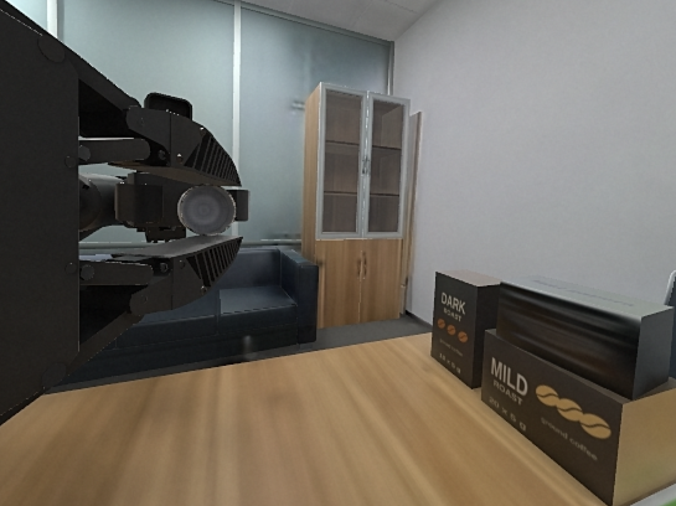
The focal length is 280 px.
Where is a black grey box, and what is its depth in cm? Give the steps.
Location: (543, 313)
Opposite edges: (574, 373), (594, 289)
Span in pixels = √((594 − 574)² + (373 − 289)²) = 86 px
Real span ≈ 9.8 cm
Depth = focal length × real span / span in pixels = 280 × 9.8 / 86 = 31.9 cm
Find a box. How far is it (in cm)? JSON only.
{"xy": [597, 435], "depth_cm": 26.4}
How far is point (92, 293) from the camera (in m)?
0.099
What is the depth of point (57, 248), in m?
0.063
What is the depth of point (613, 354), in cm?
26.2
